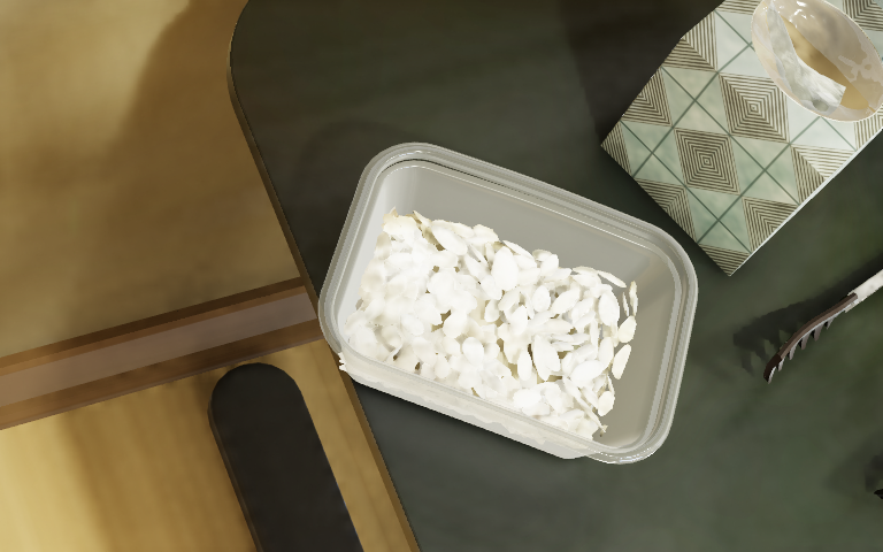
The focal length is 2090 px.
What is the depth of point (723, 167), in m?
1.160
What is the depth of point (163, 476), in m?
1.813
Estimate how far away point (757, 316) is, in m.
1.212
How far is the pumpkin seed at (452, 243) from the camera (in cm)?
112.1
